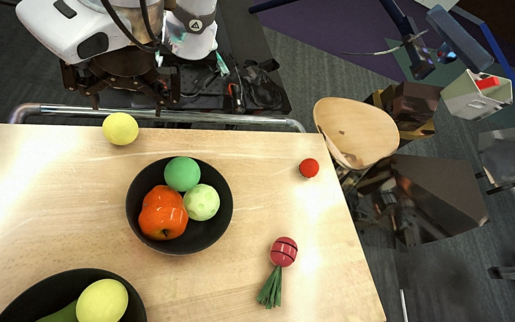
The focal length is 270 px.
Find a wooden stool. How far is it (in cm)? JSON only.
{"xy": [346, 142], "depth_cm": 86.8}
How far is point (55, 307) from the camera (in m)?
0.377
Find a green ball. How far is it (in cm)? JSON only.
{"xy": [181, 178], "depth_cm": 44.7}
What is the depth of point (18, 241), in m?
0.401
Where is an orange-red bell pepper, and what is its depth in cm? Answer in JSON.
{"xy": [156, 214], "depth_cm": 41.7}
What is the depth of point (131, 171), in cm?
50.8
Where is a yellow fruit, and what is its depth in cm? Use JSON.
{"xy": [116, 122], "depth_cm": 47.8}
